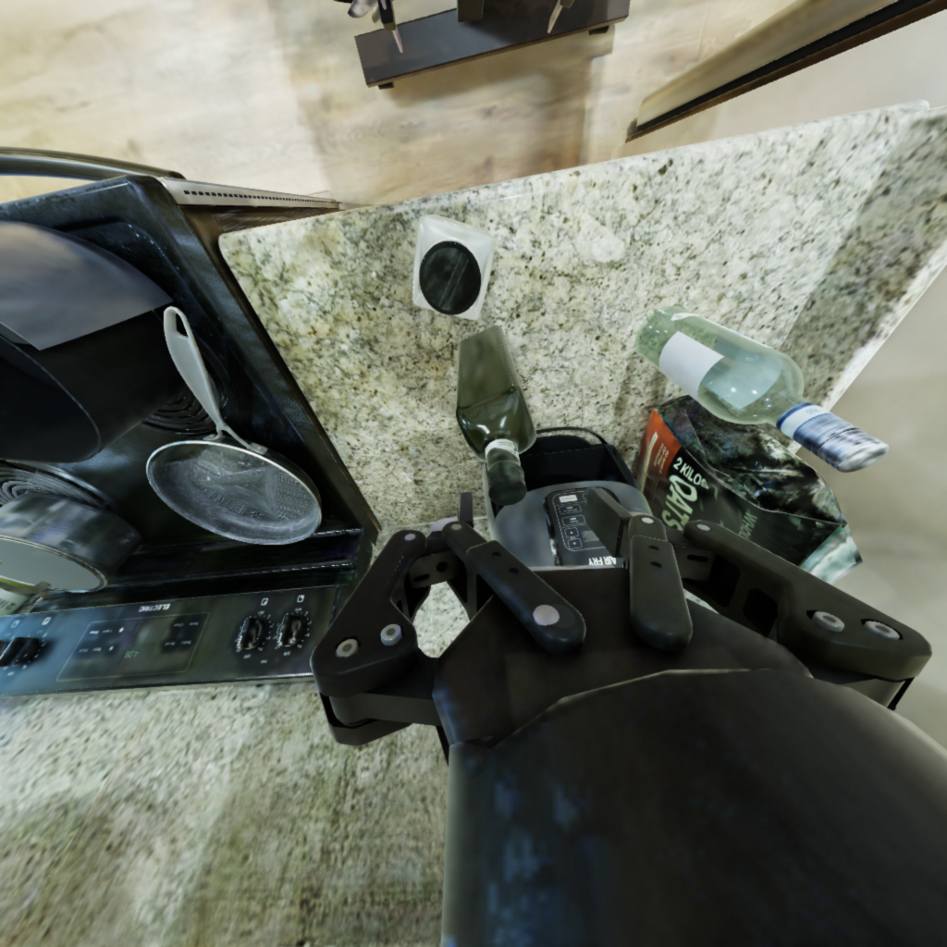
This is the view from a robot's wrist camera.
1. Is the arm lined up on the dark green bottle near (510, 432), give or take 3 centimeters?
Yes
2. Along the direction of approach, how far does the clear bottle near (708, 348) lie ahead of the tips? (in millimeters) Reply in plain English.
Looking down the gripper's axis, the fingertips are behind the clear bottle near (708, 348) by 194 millimeters.
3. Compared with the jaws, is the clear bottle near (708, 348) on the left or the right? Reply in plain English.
To center on the clear bottle near (708, 348), the arm must translate right.
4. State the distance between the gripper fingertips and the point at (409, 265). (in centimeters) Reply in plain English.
The distance from the fingertips to the point at (409, 265) is 37.7 centimeters.
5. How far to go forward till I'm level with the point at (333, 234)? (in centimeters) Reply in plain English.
Looking down the gripper's axis, the fingertips are behind the point at (333, 234) by 28.4 centimeters.
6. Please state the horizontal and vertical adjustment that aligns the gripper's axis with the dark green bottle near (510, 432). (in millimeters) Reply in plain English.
To line the gripper up with the dark green bottle near (510, 432) in its own frame, it should move 5 millimeters right and 16 millimeters up.
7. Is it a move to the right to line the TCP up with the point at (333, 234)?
No
